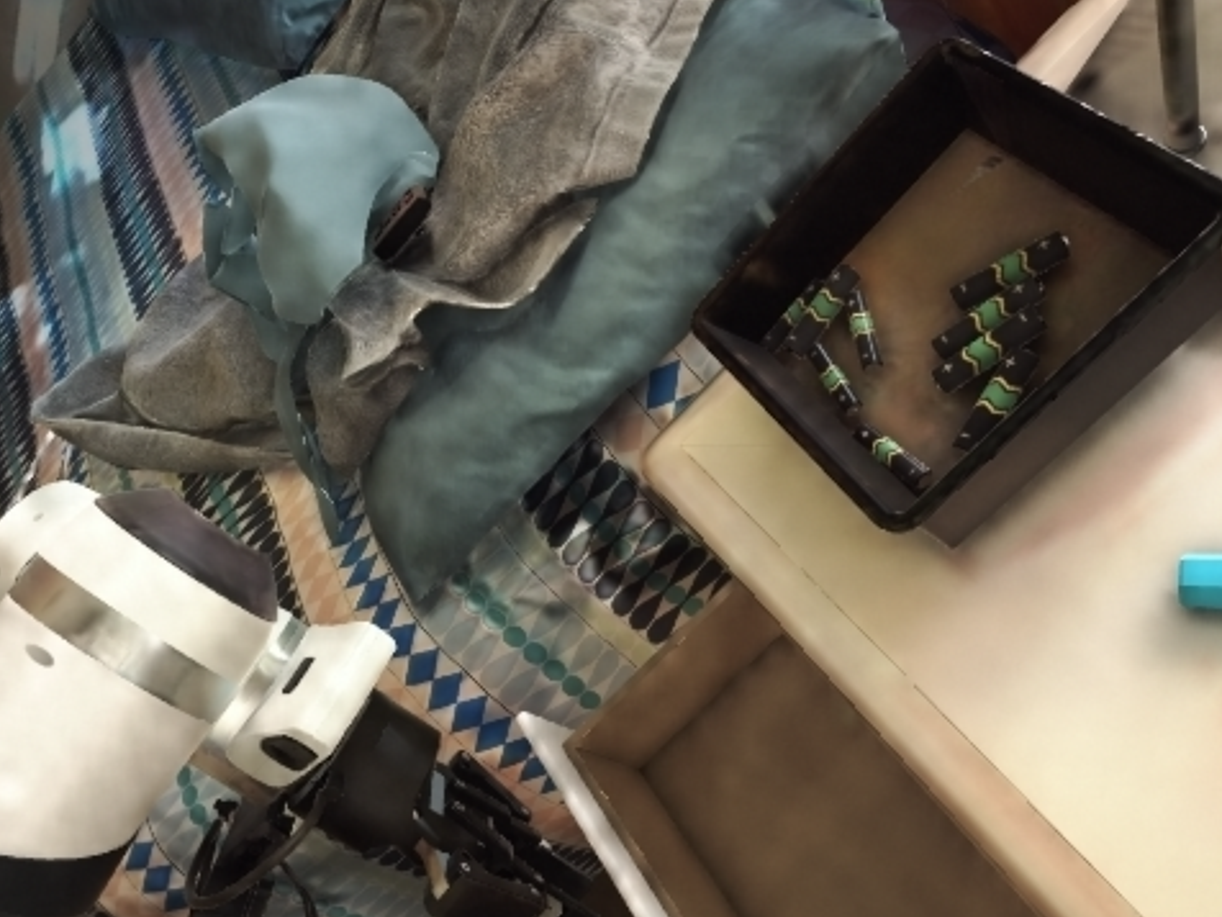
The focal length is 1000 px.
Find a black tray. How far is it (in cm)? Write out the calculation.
Location: (981, 122)
Edge pixels: (844, 144), (1108, 407)
Span in the image = √((1108 - 844)² + (407 - 144)²) = 373 px
Physical span ≈ 17.1 cm
Depth = focal length · physical span / span in the image = 1000 · 17.1 / 373 = 45.8 cm
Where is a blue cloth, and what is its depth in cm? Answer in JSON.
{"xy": [332, 168], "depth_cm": 61.6}
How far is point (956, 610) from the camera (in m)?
0.444
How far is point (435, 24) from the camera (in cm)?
80.2
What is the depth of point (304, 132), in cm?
62.5
